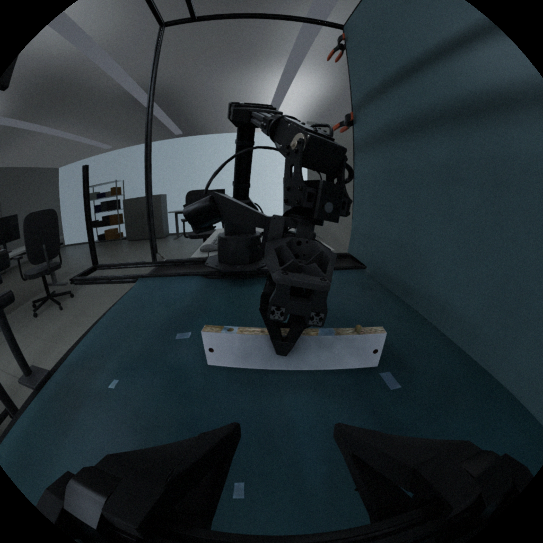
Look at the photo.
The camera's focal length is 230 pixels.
Needed: the hand-frame displacement taking the fingertips to the spot at pixel (x=254, y=342). Give it in millimeters. Answer: Left: 28 mm / up: 7 mm / forward: 152 mm
If the gripper moves 310 mm in the direction it points, is it still short of the wooden board at (x=340, y=348), or not? Answer: No
whats the distance gripper tips -> the spot at pixel (x=44, y=381)
Give it in millimeters. Answer: 381 mm
How deep is the spot at pixel (x=211, y=343) relative to the fingertips, in the gripper's pointing direction (millimeters)? Answer: 158 mm
how much left or right till im lined up with the wooden board at (x=340, y=348)
Give it in millimeters. Answer: Right: 71 mm
Give the lateral move that would center the gripper on the spot at pixel (x=211, y=343). Give it in millimeters. Answer: Left: 81 mm
